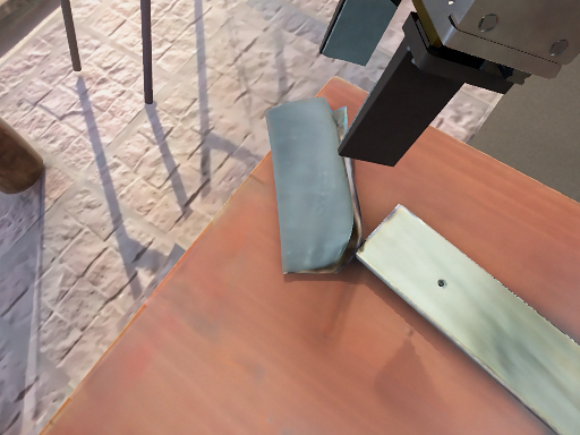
**Question:** Taking 18 centimeters as the threshold, is the wooden plank located at (x=489, y=309) beyond it from the camera?
(A) Yes
(B) No
**Answer:** A

**Question:** please estimate depth for the folded grey sheet located at (x=310, y=216)
(A) 15.6 centimeters
(B) 7.9 centimeters
(C) 61.2 centimeters
(D) 30.9 centimeters
**Answer:** D

**Question:** Camera distance of the point at (x=350, y=198)?
(A) 30.4 centimeters
(B) 60.1 centimeters
**Answer:** A

**Question:** Tell me how far into the scene the point at (x=42, y=147) sits, measured from the camera.
(A) 127.3 centimeters
(B) 70.1 centimeters
**Answer:** A

**Question:** The point at (x=50, y=67) — depth?
(A) 138.2 centimeters
(B) 79.4 centimeters
**Answer:** A

**Question:** What's the spatial distance between the folded grey sheet located at (x=310, y=216) and the point at (x=42, y=147)?
(A) 74.4 centimeters
(B) 121.1 centimeters
**Answer:** B

**Question:** Given the point at (x=130, y=286) and the point at (x=24, y=11), return the one closer to the camera.
(A) the point at (x=24, y=11)
(B) the point at (x=130, y=286)
**Answer:** B

